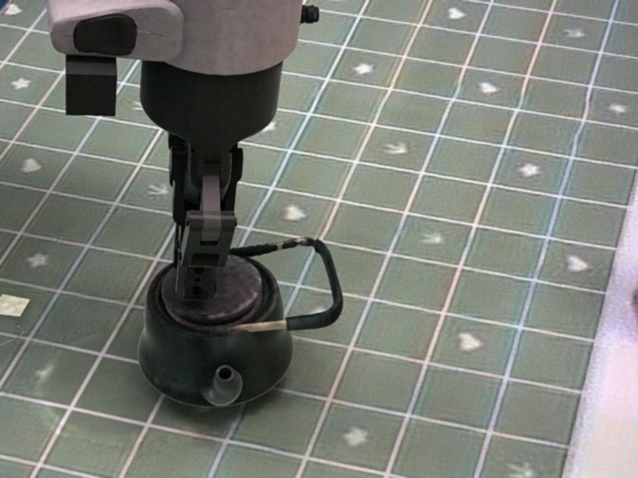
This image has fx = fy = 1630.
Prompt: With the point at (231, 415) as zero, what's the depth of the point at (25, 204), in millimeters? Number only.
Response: 162

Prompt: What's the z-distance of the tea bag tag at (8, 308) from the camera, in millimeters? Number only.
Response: 1058

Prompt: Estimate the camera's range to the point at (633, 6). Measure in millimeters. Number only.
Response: 1353

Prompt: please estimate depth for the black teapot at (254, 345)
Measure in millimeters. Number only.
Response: 957

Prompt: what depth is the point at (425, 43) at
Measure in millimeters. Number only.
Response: 1309

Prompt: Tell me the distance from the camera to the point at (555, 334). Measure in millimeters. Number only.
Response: 1040

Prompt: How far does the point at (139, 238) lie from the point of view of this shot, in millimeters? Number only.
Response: 1117

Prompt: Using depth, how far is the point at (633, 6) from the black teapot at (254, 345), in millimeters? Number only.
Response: 558

